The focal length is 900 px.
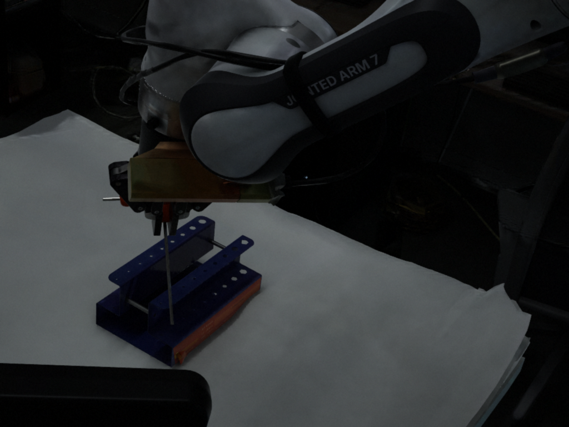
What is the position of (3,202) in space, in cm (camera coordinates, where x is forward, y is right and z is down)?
(133.0, -41.7, -1.7)

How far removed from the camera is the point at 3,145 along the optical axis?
4.790ft

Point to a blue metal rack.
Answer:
[156,337]

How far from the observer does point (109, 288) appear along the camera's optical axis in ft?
3.914

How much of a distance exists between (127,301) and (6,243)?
0.260 metres

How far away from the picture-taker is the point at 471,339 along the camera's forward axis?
44.05 inches

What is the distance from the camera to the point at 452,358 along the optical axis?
110.5 cm

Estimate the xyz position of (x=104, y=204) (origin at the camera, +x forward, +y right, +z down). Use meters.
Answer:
(1.356, -0.272, -0.013)

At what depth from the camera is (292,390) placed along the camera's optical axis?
1.077 m

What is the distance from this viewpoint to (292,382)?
1.088 m

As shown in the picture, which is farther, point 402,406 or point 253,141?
point 402,406

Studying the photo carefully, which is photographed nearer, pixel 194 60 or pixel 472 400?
pixel 194 60

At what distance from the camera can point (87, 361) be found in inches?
42.36

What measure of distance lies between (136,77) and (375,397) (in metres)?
0.518

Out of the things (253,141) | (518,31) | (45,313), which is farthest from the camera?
(45,313)

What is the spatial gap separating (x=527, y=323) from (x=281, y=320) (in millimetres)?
311

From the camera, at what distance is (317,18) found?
77.5 centimetres

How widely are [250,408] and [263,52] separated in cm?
48.0
